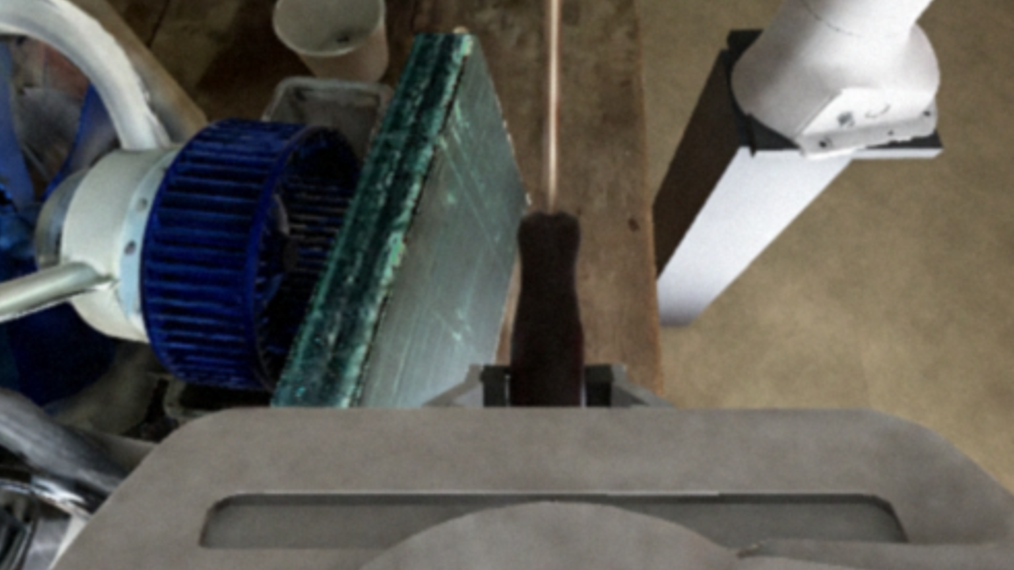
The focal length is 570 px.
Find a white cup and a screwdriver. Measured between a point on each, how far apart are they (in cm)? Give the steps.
White cup: pixel (327, 13), depth ≈ 65.1 cm
Screwdriver: pixel (552, 304), depth ≈ 18.4 cm
Gap across the image ≈ 36.1 cm
Depth gap = 65.1 − 18.4 = 46.7 cm
Distance = √(gap across the image² + depth gap²) = √(36.1² + 46.7²) = 59.0 cm
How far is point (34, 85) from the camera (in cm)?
42.7
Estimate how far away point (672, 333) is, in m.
1.33
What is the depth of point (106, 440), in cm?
33.3
